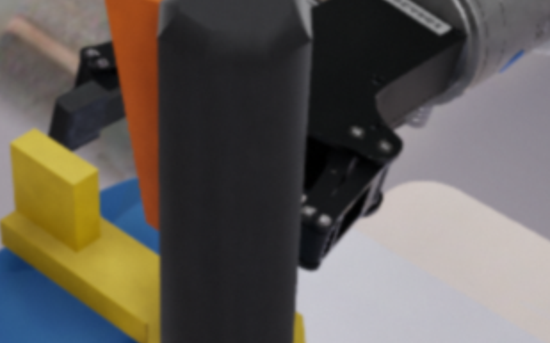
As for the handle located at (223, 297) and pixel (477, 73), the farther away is pixel (477, 73).
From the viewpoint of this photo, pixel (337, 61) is fifty-four centimetres away.
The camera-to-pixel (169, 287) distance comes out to thirty-four centimetres.
